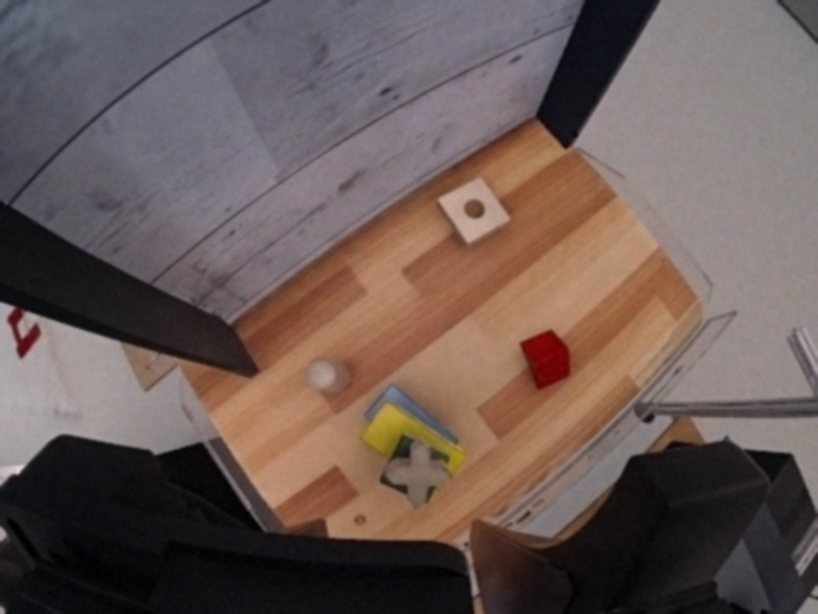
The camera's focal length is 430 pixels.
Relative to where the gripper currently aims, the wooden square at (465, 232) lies 4.9 cm to the right and 6.8 cm up.
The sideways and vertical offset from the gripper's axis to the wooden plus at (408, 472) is 0.4 cm to the right and 1.2 cm down.
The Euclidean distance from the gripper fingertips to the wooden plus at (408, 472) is 4.8 cm.
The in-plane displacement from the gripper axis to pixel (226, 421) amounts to 13.8 cm to the left and 6.3 cm down.
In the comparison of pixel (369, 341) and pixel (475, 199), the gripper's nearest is pixel (369, 341).
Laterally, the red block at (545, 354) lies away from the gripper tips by 10.5 cm to the right.
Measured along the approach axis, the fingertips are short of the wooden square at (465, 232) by 21.7 cm.
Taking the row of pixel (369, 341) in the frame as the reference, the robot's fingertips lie below it.
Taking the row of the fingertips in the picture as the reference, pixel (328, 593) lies below it.
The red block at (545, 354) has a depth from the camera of 30.0 cm.
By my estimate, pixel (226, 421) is 30.4 cm from the camera.
